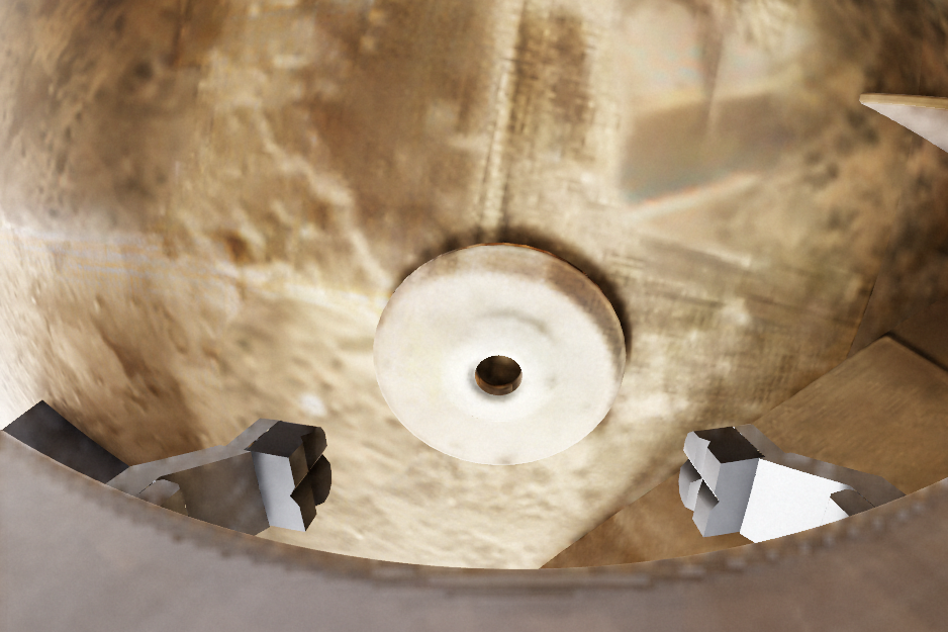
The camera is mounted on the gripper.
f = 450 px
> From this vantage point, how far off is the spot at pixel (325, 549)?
around 153 mm
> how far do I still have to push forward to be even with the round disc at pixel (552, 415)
around 37 mm
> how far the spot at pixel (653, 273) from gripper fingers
around 63 mm
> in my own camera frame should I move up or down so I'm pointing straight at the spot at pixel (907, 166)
up
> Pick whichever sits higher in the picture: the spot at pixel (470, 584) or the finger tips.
the finger tips
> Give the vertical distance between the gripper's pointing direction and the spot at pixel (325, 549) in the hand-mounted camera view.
86 mm down
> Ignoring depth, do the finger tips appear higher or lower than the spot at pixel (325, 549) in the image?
higher
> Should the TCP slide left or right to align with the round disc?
right
